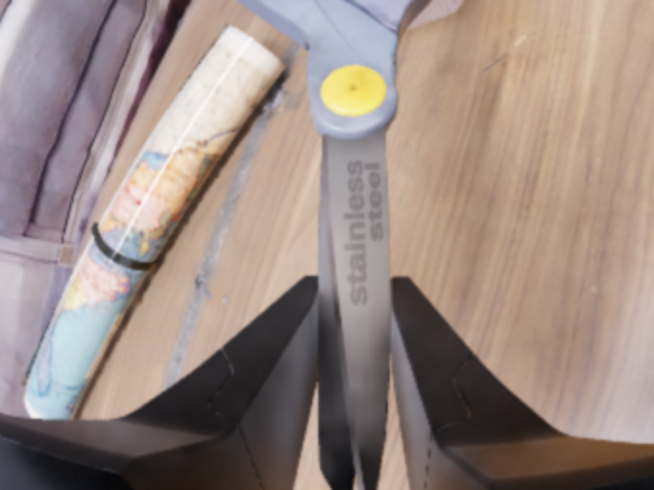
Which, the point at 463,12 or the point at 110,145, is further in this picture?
the point at 110,145

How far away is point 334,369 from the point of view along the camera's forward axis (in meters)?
0.092

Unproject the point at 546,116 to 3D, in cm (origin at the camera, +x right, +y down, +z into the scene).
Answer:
(12.4, -7.2, 23.3)

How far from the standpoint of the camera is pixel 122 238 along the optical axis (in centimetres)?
37.4

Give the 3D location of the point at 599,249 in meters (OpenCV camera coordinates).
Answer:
(0.134, 0.004, 0.200)

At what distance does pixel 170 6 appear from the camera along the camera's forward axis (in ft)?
1.822

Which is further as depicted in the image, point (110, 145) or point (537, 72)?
point (110, 145)

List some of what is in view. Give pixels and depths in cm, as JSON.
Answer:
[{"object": "rolled map", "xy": [54, 359], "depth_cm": 40.1}, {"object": "scissors", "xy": [352, 440], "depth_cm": 8.6}]

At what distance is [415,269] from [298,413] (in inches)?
7.34

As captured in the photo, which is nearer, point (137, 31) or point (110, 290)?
point (110, 290)

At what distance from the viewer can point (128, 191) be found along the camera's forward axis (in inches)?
14.62

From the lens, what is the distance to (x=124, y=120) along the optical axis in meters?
0.541

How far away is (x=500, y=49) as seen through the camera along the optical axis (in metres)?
0.262

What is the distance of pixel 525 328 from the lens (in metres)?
0.214

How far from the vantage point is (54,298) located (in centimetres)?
53.4

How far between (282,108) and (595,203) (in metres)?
0.257

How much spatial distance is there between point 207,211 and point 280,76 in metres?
0.134

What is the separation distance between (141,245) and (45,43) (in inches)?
10.95
